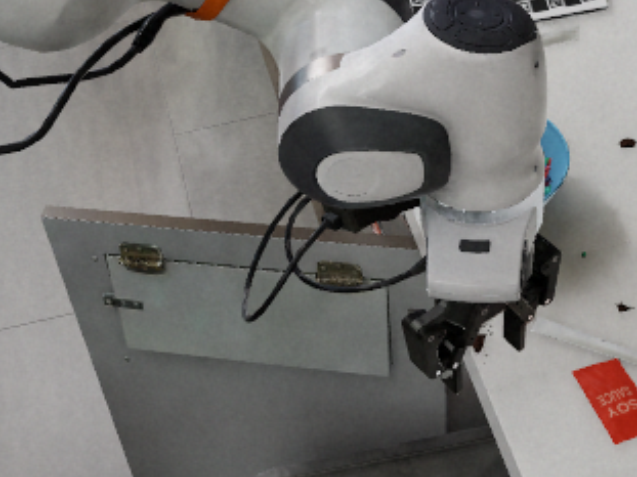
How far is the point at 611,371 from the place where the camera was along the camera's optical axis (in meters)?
1.118

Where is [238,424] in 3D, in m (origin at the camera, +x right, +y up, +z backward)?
(-0.107, -0.251, -1.619)

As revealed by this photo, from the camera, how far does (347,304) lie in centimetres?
138.6

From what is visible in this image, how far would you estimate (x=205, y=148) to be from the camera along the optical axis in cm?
269.7

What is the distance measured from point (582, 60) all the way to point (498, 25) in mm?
704

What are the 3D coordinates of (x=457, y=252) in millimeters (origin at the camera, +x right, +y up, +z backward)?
(95, -11, -832)

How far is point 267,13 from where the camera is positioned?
2.802 feet

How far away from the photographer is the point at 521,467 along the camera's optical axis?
1059mm

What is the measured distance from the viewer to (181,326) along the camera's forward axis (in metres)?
1.467

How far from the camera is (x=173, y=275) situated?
1415 mm

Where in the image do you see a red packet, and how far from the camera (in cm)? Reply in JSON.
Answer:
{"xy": [611, 389], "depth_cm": 110.2}

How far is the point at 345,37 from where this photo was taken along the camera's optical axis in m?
0.817
